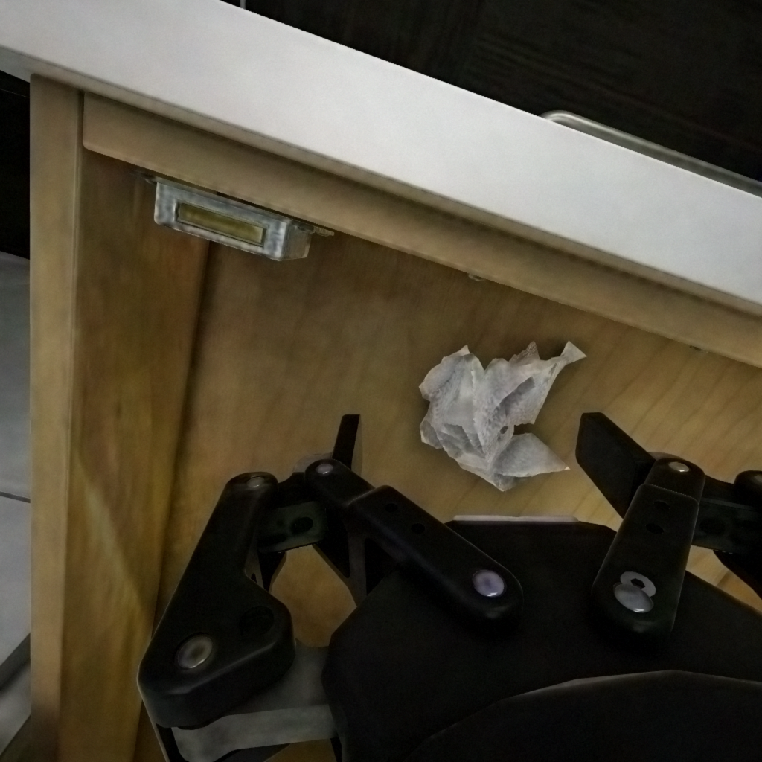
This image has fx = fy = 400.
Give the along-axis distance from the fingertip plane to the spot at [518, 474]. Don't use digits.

five millimetres

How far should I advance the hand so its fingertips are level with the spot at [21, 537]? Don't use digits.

forty-eight millimetres

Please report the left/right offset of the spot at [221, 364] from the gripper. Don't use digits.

one hundred nineteen millimetres left

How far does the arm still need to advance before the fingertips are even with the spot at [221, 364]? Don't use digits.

thirty-nine millimetres

